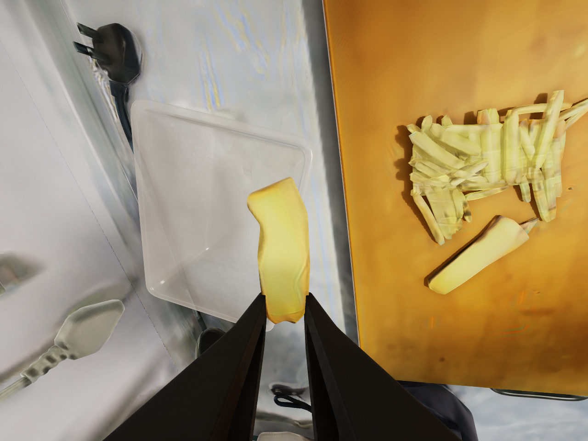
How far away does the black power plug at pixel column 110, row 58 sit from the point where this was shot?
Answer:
17.0 cm
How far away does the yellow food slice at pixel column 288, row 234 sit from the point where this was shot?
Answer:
8.3 cm
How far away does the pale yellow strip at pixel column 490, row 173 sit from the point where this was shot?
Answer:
13.5 cm
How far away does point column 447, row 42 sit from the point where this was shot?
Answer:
12.4 cm
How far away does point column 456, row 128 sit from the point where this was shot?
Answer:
13.0 cm
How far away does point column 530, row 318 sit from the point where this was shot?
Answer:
17.7 cm
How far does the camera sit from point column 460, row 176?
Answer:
13.4 cm
